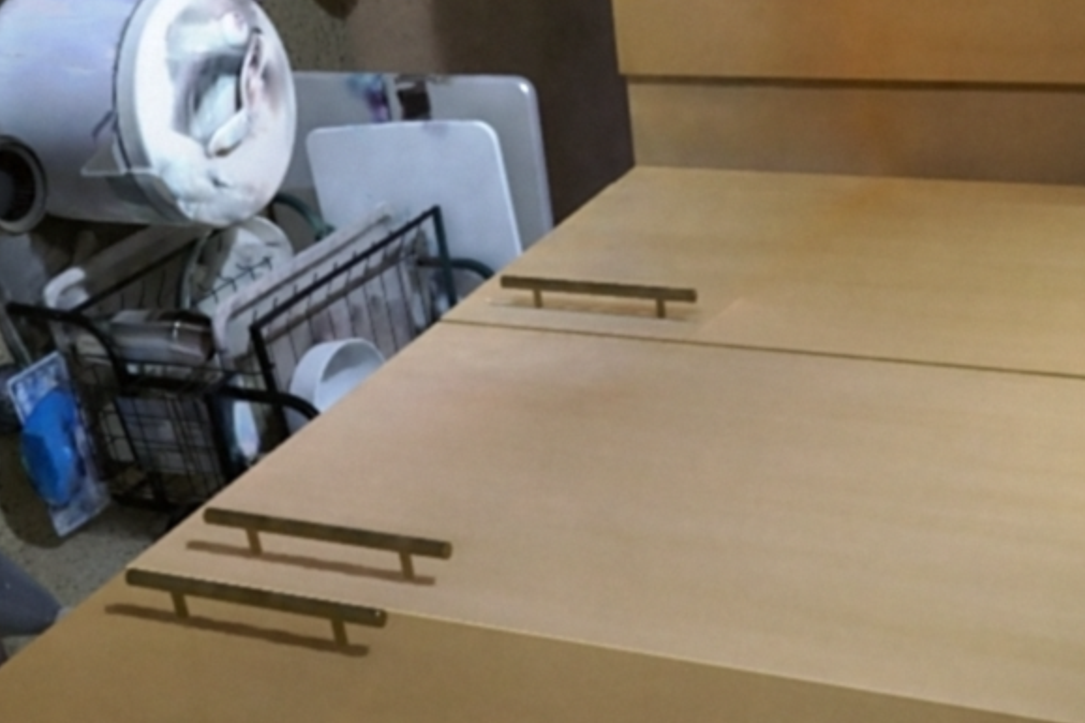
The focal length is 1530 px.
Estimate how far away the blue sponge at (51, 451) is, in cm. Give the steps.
Physical size ≈ 12.1 cm
Opposite edges: (42, 397), (60, 503)
Size in the image = √((60 - 42)² + (503 - 397)²) = 108 px
Distance from the camera = focal length · physical size / size in the image = 1530 · 12.1 / 108 = 171.4 cm
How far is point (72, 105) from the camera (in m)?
1.572
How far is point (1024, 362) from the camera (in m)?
1.279
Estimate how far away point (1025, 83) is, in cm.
161.8
